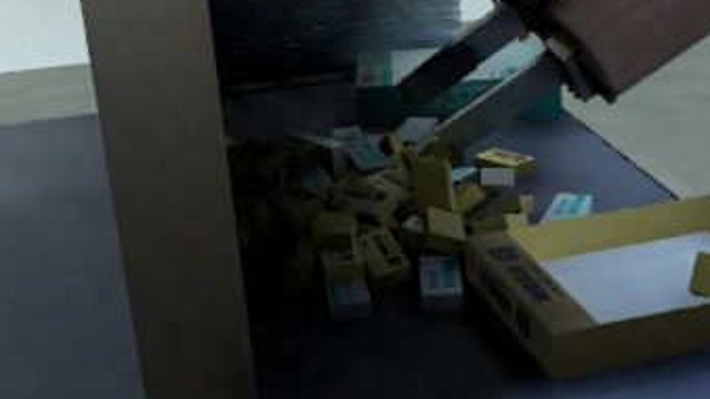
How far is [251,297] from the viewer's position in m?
0.661

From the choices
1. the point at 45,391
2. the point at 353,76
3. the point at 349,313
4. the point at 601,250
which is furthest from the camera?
the point at 353,76

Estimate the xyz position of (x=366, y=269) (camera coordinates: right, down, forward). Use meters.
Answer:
(0.007, 0.040, 0.661)

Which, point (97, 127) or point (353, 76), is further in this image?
point (353, 76)

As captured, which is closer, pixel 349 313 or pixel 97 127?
pixel 349 313

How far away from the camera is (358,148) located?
2.538 feet

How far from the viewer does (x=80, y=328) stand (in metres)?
0.634

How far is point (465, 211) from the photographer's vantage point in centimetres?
71.8

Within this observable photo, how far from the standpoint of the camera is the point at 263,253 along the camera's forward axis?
2.356 ft

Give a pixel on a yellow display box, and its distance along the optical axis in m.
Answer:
(591, 303), 0.613 m

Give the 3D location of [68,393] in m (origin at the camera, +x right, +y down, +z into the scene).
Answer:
(-0.137, 0.093, 0.568)

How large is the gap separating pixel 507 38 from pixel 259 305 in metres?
0.256

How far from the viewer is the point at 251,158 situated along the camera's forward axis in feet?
2.469

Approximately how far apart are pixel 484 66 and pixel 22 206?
0.419 metres

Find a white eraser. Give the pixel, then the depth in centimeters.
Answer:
[370,158], 75.5 centimeters

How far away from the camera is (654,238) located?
68.1cm

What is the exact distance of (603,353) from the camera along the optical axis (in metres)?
0.546

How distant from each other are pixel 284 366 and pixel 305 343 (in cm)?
2.5

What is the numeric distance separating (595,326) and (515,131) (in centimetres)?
38.0
